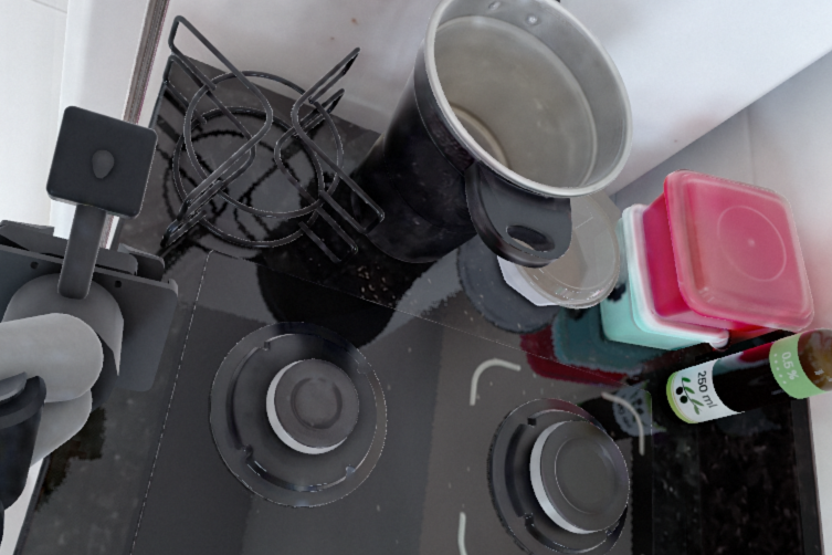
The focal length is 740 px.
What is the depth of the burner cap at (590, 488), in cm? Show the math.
True size ≈ 9.1 cm
Edges: (559, 424), (609, 526)
Apparent size = √((609 − 559)² + (526 − 424)²) = 114 px
Depth = focal length × true size ÷ apparent size = 740 × 9.1 ÷ 114 = 59.1 cm
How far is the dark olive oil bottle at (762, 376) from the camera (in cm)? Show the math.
True size ≈ 5.1 cm
Edges: (755, 347), (770, 405)
Apparent size = √((770 − 755)² + (405 − 347)²) = 60 px
Depth = focal length × true size ÷ apparent size = 740 × 5.1 ÷ 60 = 62.9 cm
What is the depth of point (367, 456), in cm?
58.1
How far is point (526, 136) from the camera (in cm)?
62.4
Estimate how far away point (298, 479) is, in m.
0.544
